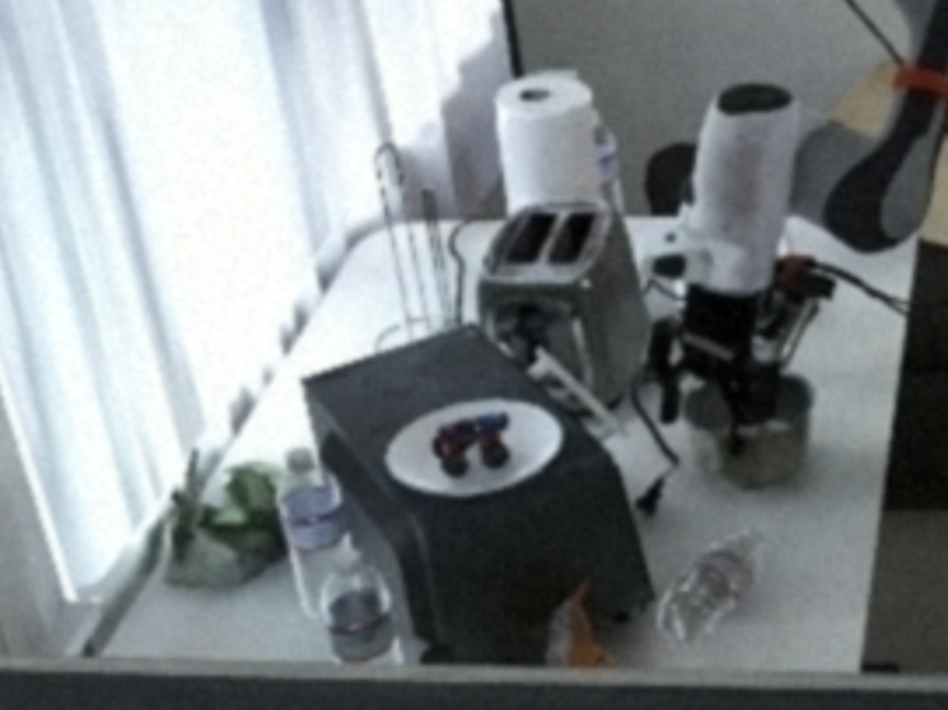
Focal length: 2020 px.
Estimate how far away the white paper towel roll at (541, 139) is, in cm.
255.2
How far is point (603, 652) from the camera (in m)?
2.037
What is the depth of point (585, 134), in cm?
254.4
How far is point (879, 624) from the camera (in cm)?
322.9
